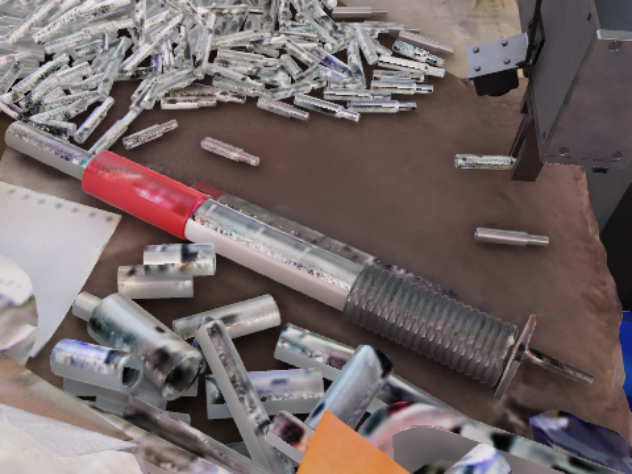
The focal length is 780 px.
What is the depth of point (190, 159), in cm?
56.2
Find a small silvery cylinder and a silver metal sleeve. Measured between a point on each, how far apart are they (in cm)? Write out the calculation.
Small silvery cylinder: pixel (490, 163), depth ≈ 51.6 cm
Silver metal sleeve: pixel (516, 236), depth ≈ 50.0 cm
Offset across the image ≈ 4.9 cm
Depth offset = 51.6 - 50.0 = 1.6 cm
Distance = √(offset across the image² + depth offset²) = √(4.9² + 1.6²) = 5.2 cm
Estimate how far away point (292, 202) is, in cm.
53.5
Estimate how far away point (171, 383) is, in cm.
42.1
